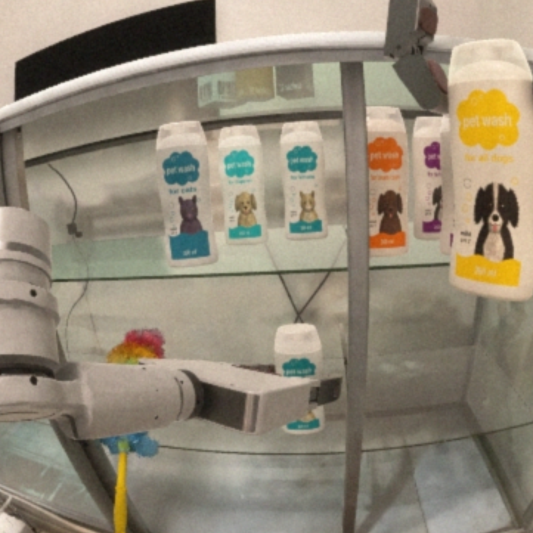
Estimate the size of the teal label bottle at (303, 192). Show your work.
Physical span ≈ 19.9 cm
Edges: (300, 121), (306, 240)
Apparent span = √((306 - 300)² + (240 - 121)²) = 119 px
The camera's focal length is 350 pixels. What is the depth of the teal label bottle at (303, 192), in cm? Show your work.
Distance = focal length · physical span / apparent span = 350 · 19.9 / 119 = 58.5 cm
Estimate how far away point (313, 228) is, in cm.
58.6
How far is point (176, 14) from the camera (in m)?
0.776
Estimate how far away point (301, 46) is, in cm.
30.8
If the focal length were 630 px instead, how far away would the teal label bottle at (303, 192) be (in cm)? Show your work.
Distance = focal length · physical span / apparent span = 630 · 19.9 / 119 = 105.4 cm
